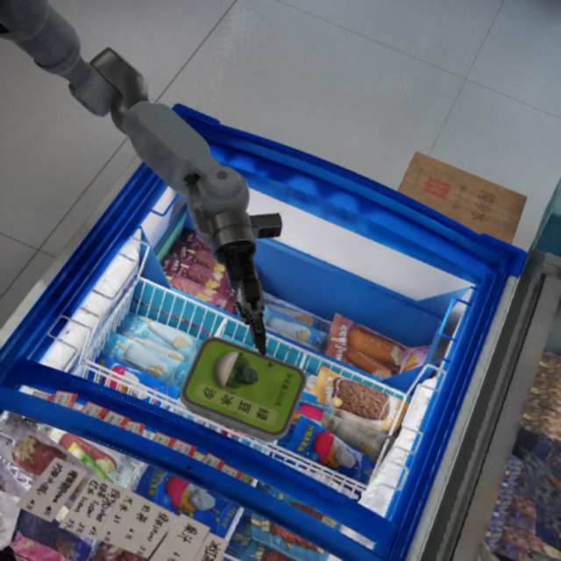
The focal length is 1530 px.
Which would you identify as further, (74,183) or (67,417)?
(74,183)

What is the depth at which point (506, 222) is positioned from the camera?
3.763m

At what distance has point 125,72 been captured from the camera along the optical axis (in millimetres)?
2740

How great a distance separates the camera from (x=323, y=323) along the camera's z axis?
10.523ft

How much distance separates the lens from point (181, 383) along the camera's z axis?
2.930 meters

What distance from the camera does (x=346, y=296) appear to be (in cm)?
321.9

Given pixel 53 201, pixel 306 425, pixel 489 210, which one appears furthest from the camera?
pixel 53 201

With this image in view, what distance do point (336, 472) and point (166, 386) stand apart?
15.15 inches

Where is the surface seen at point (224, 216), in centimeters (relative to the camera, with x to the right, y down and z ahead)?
(-9.3, -10.7, 255.7)

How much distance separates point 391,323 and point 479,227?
59.7 centimetres

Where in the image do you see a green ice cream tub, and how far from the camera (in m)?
(266,413), 2.445 m

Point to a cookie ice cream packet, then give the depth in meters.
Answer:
(358, 399), 2.923 meters

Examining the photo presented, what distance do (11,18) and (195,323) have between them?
2.625ft

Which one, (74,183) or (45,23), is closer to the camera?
(45,23)

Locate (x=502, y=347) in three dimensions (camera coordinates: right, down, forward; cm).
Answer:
(41.4, 12.5, 285.8)

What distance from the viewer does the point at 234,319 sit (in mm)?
2979

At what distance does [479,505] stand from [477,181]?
1.443 meters

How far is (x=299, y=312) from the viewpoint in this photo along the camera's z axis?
3.204m

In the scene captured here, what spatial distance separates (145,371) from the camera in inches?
115.13
